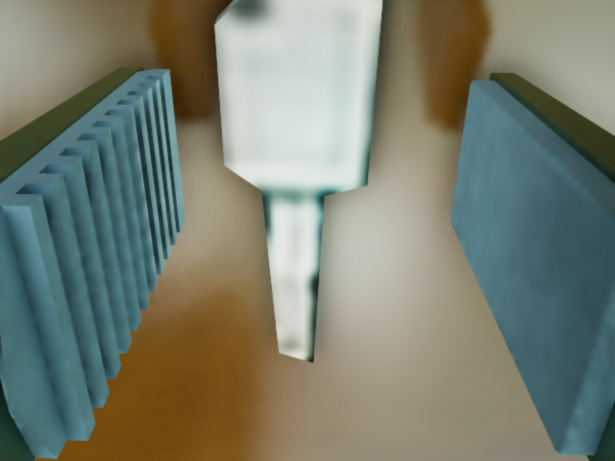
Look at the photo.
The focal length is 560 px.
[request] distance from camera to the point at column 287, row 30?
[reply] Approximately 8 cm
[request] i need the depth for the point at column 296, row 113
[reply] Approximately 9 cm
[request] how far away is the point at column 229, row 100 from the camera in this shot
[reply] Approximately 9 cm
[request] I'd like to know the distance between the point at column 328, row 321 and the point at column 229, row 100.
[reply] Approximately 6 cm
[request] From where the camera sits, does the point at column 205, row 376 lie nearer than the point at column 536, row 12?
[reply] No
[request] From where this photo was taken, how far away is the point at column 77, row 71?
[reply] Approximately 9 cm
